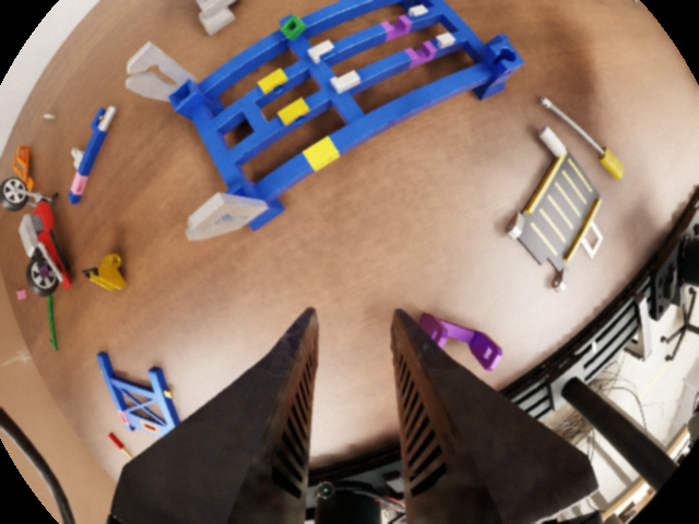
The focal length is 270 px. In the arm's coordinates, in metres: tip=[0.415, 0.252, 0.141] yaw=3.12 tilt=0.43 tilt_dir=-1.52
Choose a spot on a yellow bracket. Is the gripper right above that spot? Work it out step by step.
Yellow bracket: pixel (113, 280)
Going straight down, the gripper lands at: (356, 270)
Error right in the image: about -0.224 m
Error up in the image: about -0.010 m
Image right, in the arm's axes = (cos(yaw), sin(yaw)) = (cos(3.12), sin(3.12)) = (-1.000, 0.022)
Image up, in the arm's axes = (-sin(yaw), cos(yaw)) = (-0.022, -1.000)
Move = error right * image right + error up * image up = -0.224 * (-1.000, 0.022) + (-0.010) * (-0.022, -1.000) = (0.224, 0.005) m
Goal = tip + move = (0.415, 0.252) + (0.224, 0.005) = (0.639, 0.257) m
Length of the move = sqrt(0.224^2 + 0.005^2) = 0.224 m
Lined up (within 0.02 m)? 0.224 >= 0.02, so no
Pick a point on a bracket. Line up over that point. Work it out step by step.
Bracket: pixel (482, 353)
Going straight down, the gripper lands at: (356, 270)
Error right in the image: about 0.089 m
Error up in the image: about -0.054 m
Image right, in the arm's axes = (cos(yaw), sin(yaw)) = (cos(3.12), sin(3.12)) = (-1.000, 0.022)
Image up, in the arm's axes = (-sin(yaw), cos(yaw)) = (-0.022, -1.000)
Move = error right * image right + error up * image up = 0.089 * (-1.000, 0.022) + (-0.054) * (-0.022, -1.000) = (-0.088, 0.056) m
Goal = tip + move = (0.415, 0.252) + (-0.088, 0.056) = (0.327, 0.308) m
Length of the move = sqrt((-0.088)^2 + 0.056^2) = 0.104 m
Lined up to begin with (within 0.02 m)? 0.104 >= 0.02, so no
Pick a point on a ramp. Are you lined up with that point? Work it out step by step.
Ramp: pixel (577, 206)
Going straight down, the gripper lands at: (356, 270)
Error right in the image: about 0.193 m
Error up in the image: about 0.056 m
Image right, in the arm's axes = (cos(yaw), sin(yaw)) = (cos(3.12), sin(3.12)) = (-1.000, 0.022)
Image up, in the arm's axes = (-sin(yaw), cos(yaw)) = (-0.022, -1.000)
Move = error right * image right + error up * image up = 0.193 * (-1.000, 0.022) + 0.056 * (-0.022, -1.000) = (-0.194, -0.052) m
Goal = tip + move = (0.415, 0.252) + (-0.194, -0.052) = (0.221, 0.200) m
Length of the move = sqrt((-0.194)^2 + (-0.052)^2) = 0.201 m
Lined up (within 0.02 m)? 0.201 >= 0.02, so no
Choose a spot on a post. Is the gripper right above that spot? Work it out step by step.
Post: pixel (80, 182)
Going straight down, the gripper lands at: (356, 270)
Error right in the image: about -0.303 m
Error up in the image: about 0.092 m
Image right, in the arm's axes = (cos(yaw), sin(yaw)) = (cos(3.12), sin(3.12)) = (-1.000, 0.022)
Image up, in the arm's axes = (-sin(yaw), cos(yaw)) = (-0.022, -1.000)
Move = error right * image right + error up * image up = -0.303 * (-1.000, 0.022) + 0.092 * (-0.022, -1.000) = (0.301, -0.099) m
Goal = tip + move = (0.415, 0.252) + (0.301, -0.099) = (0.716, 0.153) m
Length of the move = sqrt(0.301^2 + (-0.099)^2) = 0.317 m
Lined up (within 0.02 m)? 0.317 >= 0.02, so no
